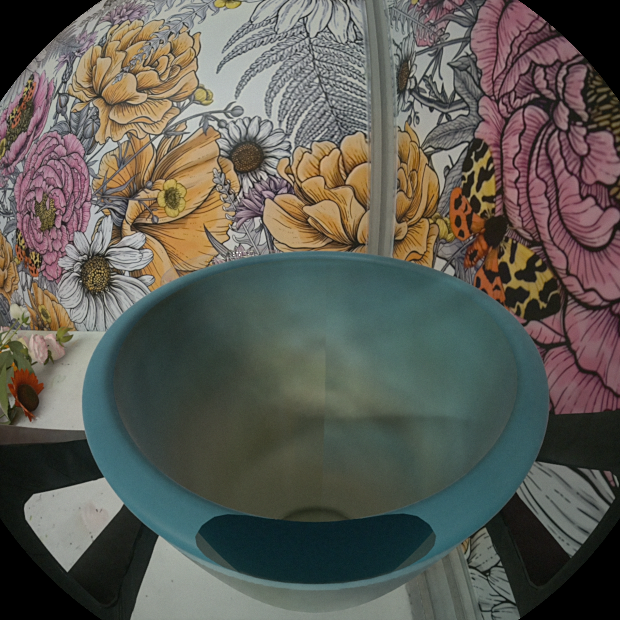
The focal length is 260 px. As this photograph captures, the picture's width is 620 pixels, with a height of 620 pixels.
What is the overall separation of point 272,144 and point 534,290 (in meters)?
0.39

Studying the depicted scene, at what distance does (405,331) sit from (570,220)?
5.22 inches

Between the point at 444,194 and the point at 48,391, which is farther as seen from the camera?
the point at 48,391

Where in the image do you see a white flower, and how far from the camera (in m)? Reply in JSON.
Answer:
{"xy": [18, 314], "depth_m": 0.318}

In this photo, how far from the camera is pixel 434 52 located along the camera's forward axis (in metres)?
0.15

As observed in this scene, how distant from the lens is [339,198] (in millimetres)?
384

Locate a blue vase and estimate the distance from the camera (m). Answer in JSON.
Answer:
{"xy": [406, 407], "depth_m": 0.075}

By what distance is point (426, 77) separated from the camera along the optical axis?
7.39 inches

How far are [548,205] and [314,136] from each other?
344 mm

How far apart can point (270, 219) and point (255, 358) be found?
1.175 feet

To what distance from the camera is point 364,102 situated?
30.9 cm

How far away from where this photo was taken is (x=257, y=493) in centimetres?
11.9

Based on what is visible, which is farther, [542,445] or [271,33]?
[271,33]

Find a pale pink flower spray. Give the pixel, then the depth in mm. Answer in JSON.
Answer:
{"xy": [49, 348], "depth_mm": 320}

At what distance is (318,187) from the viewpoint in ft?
1.23

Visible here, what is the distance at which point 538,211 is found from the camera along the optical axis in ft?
0.35

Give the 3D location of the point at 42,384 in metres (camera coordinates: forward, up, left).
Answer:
(0.263, -0.131, 0.471)

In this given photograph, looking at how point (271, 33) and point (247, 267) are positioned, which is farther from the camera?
point (271, 33)

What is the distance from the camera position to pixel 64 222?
35.1cm

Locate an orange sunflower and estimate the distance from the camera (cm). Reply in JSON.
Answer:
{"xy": [33, 389], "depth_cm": 23.1}

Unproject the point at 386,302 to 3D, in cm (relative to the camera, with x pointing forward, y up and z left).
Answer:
(6.5, 0.2, -2.0)
